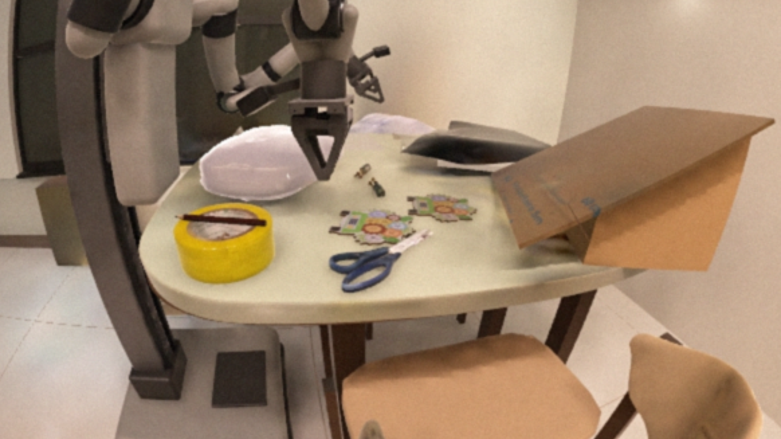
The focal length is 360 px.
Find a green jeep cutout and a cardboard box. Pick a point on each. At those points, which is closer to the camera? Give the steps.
Green jeep cutout: at (446, 204), depth: about 58.0 cm
Cardboard box: at (666, 215), depth: about 41.0 cm
Depths: 41.0 < 58.0
Answer: cardboard box
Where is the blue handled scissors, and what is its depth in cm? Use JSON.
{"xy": [357, 269], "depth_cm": 36.3}
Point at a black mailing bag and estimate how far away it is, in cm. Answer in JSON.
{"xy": [483, 144], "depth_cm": 78.2}
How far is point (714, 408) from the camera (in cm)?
29.1
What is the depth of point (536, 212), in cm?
44.4
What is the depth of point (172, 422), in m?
0.58
